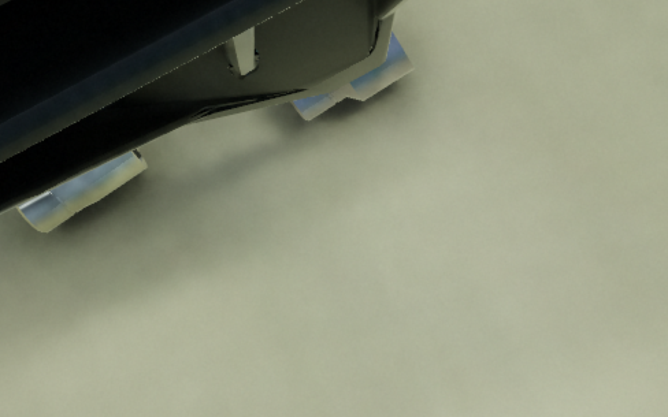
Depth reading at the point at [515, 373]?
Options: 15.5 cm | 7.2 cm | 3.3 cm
15.5 cm
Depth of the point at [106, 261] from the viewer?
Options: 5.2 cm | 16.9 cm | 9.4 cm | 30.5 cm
16.9 cm
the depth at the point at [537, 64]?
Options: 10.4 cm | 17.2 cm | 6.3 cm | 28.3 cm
17.2 cm
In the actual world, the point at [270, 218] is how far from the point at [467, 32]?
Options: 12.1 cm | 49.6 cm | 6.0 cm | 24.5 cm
6.0 cm
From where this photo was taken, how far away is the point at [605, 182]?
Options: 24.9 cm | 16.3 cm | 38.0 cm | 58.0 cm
16.3 cm
